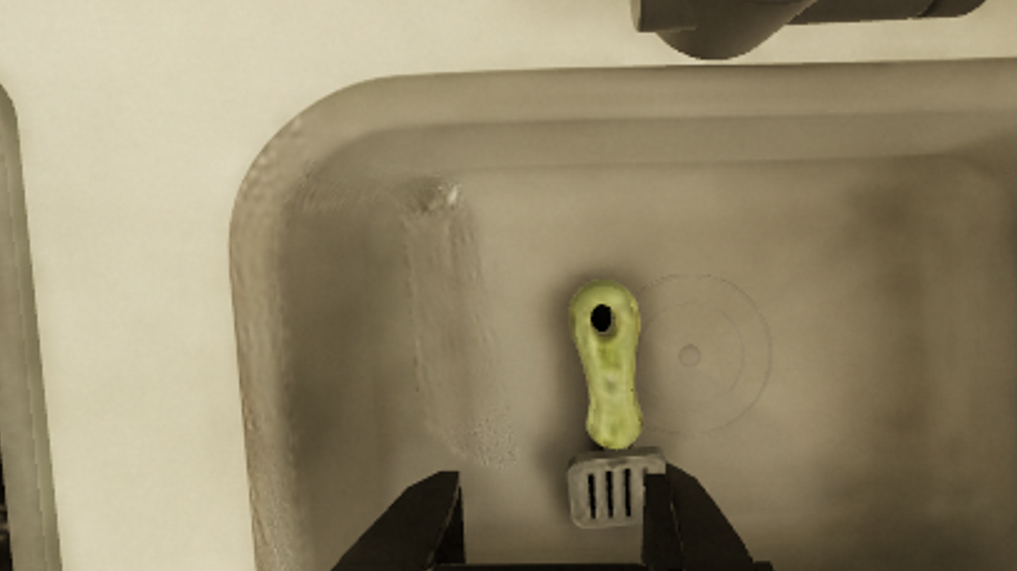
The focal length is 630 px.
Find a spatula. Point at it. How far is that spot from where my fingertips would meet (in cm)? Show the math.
Where the fingertips would meet: at (560, 500), depth ≈ 14.1 cm
Spatula: at (624, 430), depth ≈ 20.8 cm
Forward = object depth − fingertip depth = 20.8 − 14.1 = 6.7 cm
Right of the fingertips ≈ 1.9 cm
Down from the fingertips ≈ 0.6 cm
Straight-line distance = √(forward² + right² + down²) = √(6.7² + 1.9² + 0.6²) = 7.0 cm
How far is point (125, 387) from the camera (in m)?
0.158
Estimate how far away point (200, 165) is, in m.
0.156
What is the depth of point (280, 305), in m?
0.154
